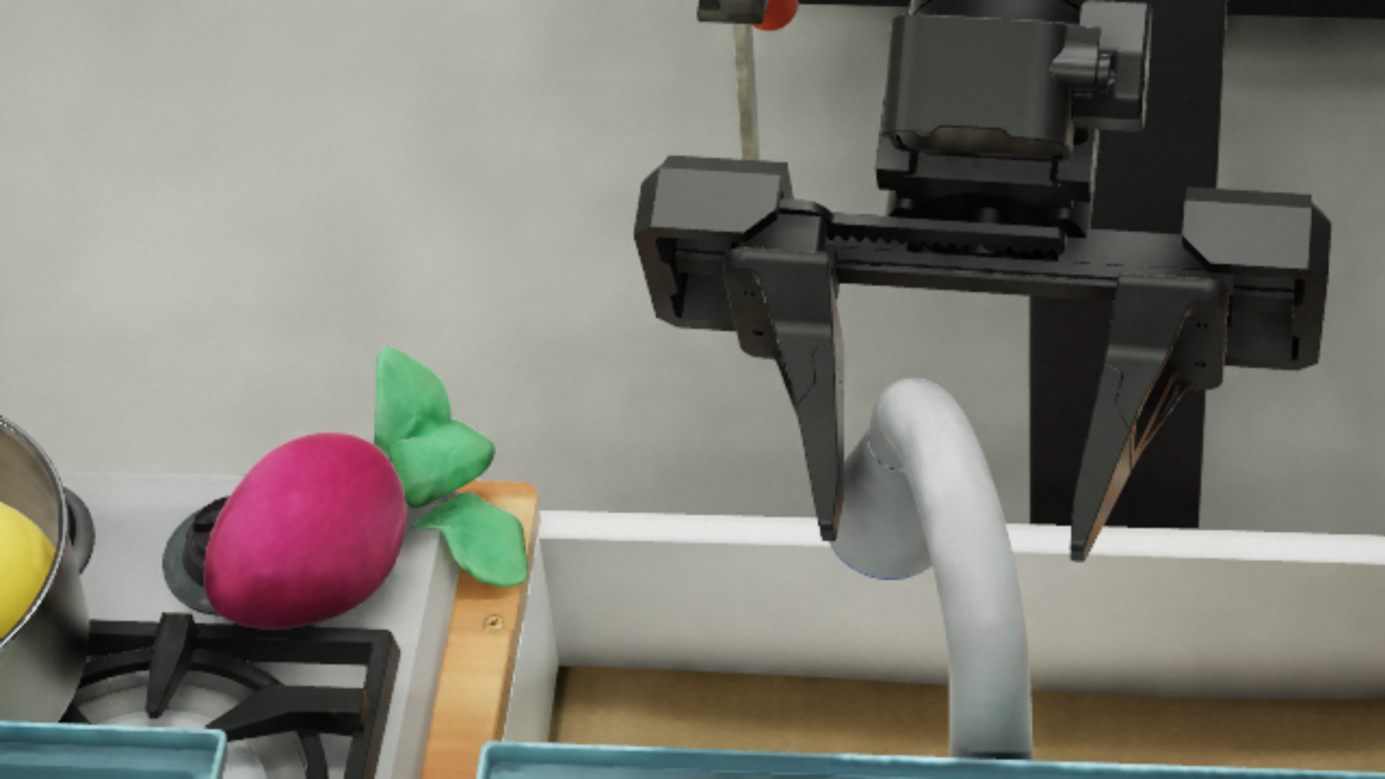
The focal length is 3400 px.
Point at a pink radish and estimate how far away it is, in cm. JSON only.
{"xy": [336, 533], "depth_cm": 106.3}
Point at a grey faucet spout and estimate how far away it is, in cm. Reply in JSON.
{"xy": [942, 516], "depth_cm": 84.3}
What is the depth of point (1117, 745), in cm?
116.3
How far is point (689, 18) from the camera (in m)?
2.167
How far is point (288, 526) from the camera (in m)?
1.057
